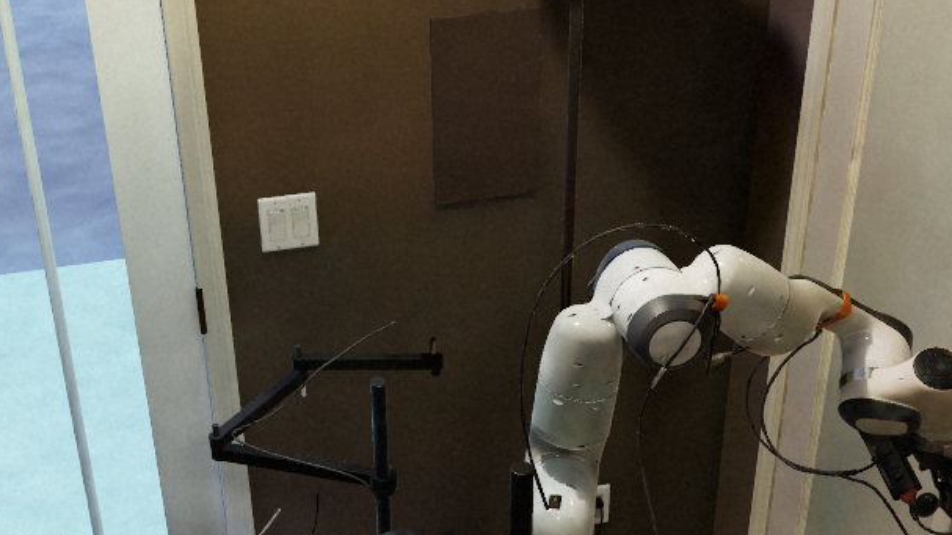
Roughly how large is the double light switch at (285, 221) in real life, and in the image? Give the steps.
True size ≈ 11.1 cm
Endpoints: (260, 225), (316, 218)
Size in the image = √((316 − 260)² + (225 − 218)²) = 56 px
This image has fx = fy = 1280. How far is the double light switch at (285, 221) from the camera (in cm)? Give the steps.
Distance = focal length × true size / size in the image = 1280 × 11.1 / 56 = 253.7 cm
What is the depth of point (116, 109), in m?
2.329
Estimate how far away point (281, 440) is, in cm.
274.5
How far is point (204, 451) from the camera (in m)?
2.716
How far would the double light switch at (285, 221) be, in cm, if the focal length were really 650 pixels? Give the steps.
Distance = focal length × true size / size in the image = 650 × 11.1 / 56 = 128.8 cm
